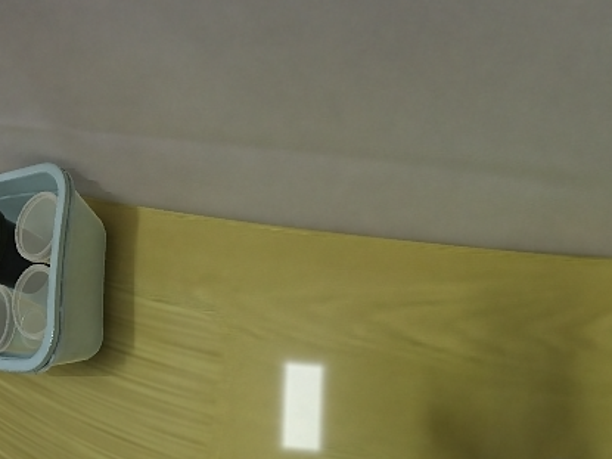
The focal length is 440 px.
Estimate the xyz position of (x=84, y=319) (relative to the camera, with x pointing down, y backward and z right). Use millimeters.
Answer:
(72, -311, -173)

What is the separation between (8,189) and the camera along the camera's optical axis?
1.080ft

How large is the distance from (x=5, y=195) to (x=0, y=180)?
0.087 ft

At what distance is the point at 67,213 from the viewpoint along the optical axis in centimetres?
29.4

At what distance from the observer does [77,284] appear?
1.004ft

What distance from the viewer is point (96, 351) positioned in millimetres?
335

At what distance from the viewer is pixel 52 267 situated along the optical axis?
27.7 centimetres

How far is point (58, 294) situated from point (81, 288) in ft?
0.129

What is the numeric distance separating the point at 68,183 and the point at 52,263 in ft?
0.202

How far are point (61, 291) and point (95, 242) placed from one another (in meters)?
0.073

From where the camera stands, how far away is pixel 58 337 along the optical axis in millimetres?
268

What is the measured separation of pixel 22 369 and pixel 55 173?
0.144 meters

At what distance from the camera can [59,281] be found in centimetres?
27.7

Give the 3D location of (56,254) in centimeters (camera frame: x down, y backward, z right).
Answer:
(2.2, -27.9, -17.7)

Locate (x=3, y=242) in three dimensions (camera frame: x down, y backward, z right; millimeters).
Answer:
(18, -307, -250)

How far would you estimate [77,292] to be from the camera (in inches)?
11.98

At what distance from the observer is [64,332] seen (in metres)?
0.271
